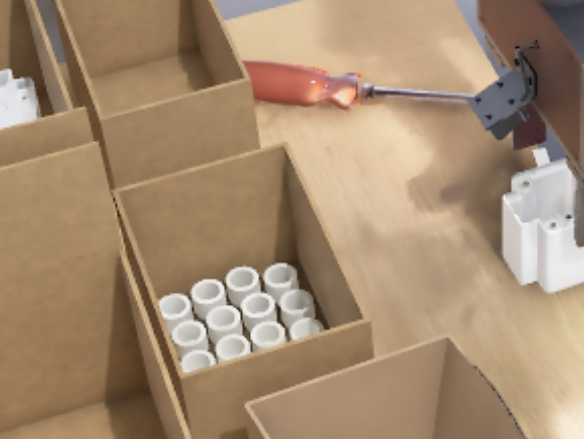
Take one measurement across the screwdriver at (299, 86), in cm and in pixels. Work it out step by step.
Actual span ≈ 2.9 cm
Edge pixels: (298, 106), (302, 65)
Apparent span = sqrt((302 - 298)^2 + (106 - 65)^2) = 41 px
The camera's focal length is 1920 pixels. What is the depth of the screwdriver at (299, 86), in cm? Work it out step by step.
Depth = focal length * actual span / apparent span = 1920 * 2.9 / 41 = 135.8 cm
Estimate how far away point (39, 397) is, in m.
1.15
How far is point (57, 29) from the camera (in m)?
1.38
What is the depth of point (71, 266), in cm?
108.3
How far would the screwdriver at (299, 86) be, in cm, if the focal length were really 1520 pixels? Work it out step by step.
Depth = focal length * actual span / apparent span = 1520 * 2.9 / 41 = 107.5 cm
